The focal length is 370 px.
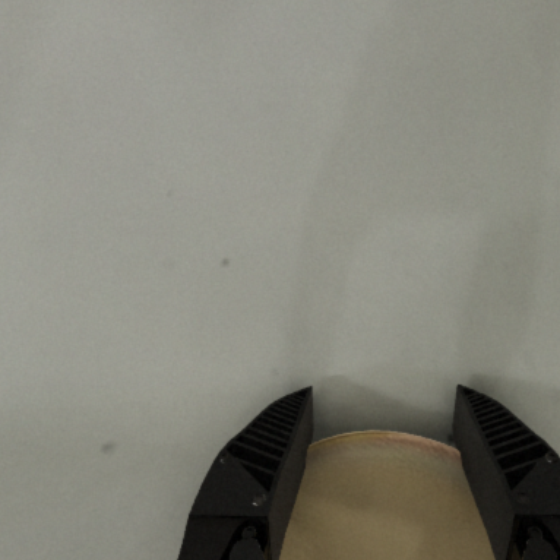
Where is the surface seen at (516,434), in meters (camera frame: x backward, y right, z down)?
(-0.115, 0.088, 0.057)

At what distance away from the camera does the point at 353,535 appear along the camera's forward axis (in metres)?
0.144

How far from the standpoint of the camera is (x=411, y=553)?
136 millimetres

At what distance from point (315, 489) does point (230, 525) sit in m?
0.056

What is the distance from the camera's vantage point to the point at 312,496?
0.497 ft

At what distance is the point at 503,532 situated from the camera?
0.315 feet

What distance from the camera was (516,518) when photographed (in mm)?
87

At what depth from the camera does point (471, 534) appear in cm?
13.1

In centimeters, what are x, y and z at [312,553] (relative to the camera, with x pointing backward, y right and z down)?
(-14.7, 1.8, 10.9)

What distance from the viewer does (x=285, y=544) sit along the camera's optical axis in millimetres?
151

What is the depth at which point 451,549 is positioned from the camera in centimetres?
13.2

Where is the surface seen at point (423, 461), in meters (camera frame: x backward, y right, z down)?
(-0.141, 0.063, 0.076)

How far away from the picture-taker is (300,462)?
146 mm
